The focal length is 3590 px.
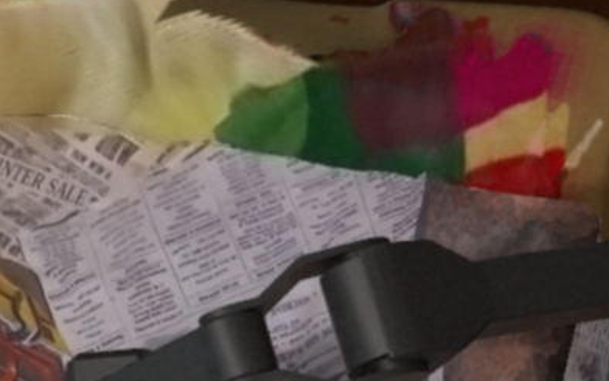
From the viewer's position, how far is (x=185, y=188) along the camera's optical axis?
8.065 ft

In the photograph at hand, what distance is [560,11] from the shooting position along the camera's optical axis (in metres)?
2.391

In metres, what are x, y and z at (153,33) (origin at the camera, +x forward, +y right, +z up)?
(2.580, -0.109, 0.113)

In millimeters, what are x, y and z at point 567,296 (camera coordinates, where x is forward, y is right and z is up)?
(2100, 154, -62)

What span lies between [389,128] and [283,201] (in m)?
0.090

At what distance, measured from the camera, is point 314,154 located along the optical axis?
7.968 feet

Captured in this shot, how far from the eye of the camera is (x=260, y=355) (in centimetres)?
203.3

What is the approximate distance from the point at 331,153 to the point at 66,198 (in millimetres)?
203

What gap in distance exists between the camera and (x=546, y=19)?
7.841 ft

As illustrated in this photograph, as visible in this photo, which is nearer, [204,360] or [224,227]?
[204,360]

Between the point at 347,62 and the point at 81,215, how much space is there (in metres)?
0.218

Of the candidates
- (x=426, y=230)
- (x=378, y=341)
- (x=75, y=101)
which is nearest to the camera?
(x=378, y=341)

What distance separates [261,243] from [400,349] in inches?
16.27

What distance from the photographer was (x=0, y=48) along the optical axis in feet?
8.455

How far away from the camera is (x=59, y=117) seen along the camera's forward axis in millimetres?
2533

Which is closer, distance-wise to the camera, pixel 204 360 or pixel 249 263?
pixel 204 360

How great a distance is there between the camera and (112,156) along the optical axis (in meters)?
2.495

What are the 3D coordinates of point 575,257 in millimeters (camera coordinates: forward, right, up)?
(2112, 159, -39)

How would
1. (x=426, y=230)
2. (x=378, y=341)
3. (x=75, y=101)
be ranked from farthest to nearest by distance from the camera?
1. (x=75, y=101)
2. (x=426, y=230)
3. (x=378, y=341)

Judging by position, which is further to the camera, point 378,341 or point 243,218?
point 243,218

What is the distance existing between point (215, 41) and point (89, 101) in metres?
0.098

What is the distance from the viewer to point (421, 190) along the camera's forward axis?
2379mm

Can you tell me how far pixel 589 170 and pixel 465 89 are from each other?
107 mm
